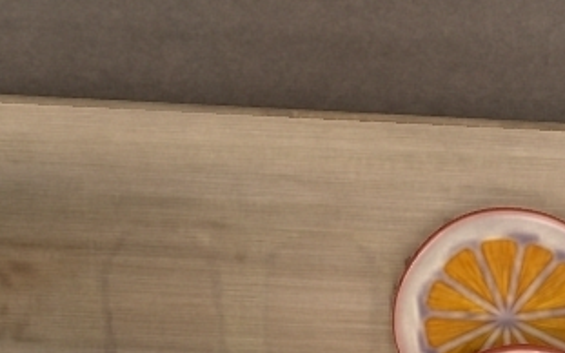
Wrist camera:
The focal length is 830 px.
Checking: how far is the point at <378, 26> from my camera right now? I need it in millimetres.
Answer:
Approximately 220mm.
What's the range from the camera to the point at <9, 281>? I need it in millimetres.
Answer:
Approximately 221mm.
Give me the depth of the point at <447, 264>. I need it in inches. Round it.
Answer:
Approximately 8in.
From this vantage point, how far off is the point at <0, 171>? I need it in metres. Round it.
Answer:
Approximately 0.22m.
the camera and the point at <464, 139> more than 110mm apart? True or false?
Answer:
True.
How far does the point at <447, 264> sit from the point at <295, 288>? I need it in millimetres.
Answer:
Approximately 39mm.
